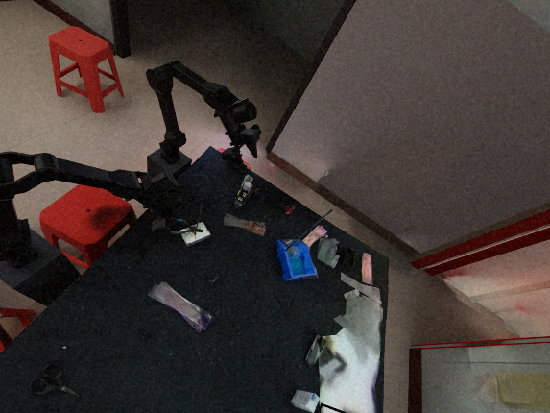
Q: Which one is farther, camera-wise: the small white carton at (309,402) or the flat pinched strip at (227,219)?
A: flat pinched strip
Q: how far apart the black scissors at (52,387) and the flat pinched strip at (227,219)
Answer in inches. Roughly is fine. Leave out the unit.
A: 28
Q: Tell me the distance from the viewpoint to the black scissors at (52,387). Answer in inches. Roughly is fine. Leave out the unit.
A: 23
Q: How do the surface at (310,70) and the surface at (49,382) compare, which is closer to the camera?
A: surface at (49,382)
Q: How far apart are the small white carton at (309,402) and the blue plastic bin at (306,266) in real space, point to point? Answer in inches. Roughly is fine. Leave out the unit.
A: 19
Q: Is the blue plastic bin at (306,266) nearer than 71 inches to the camera or not? Answer yes or no.
A: yes
Q: Give me the direct distance from the surface at (91,240) to the surface at (310,70). Answer in inches. Roughly is fine. Leave out the unit.
A: 72
